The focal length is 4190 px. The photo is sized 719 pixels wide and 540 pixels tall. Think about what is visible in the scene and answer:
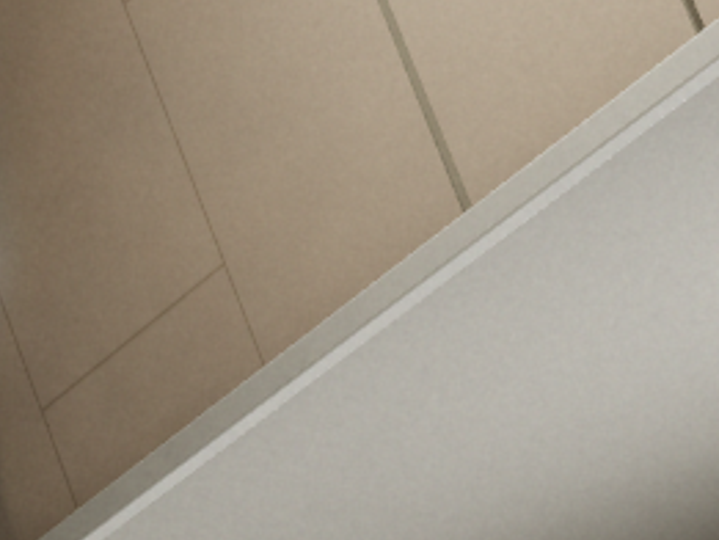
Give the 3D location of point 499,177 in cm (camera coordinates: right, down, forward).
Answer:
(13.0, -8.6, 389.8)

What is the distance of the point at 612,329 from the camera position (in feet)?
14.364

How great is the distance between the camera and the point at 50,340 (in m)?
4.389

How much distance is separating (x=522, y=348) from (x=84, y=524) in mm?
488

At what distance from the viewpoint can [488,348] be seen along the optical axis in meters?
4.280

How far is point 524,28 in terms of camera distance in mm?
3864

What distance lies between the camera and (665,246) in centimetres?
417.6

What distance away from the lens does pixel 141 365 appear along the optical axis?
4284 millimetres

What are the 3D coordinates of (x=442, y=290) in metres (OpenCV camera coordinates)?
(0.080, 0.020, 4.045)

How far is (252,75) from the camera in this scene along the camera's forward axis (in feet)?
13.577

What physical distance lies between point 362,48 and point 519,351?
0.456 metres

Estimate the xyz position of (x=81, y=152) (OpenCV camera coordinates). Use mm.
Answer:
(-288, -121, 4336)

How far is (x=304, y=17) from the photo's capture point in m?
4.078

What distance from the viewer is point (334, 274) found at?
4068mm

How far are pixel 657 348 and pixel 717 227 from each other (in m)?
0.352
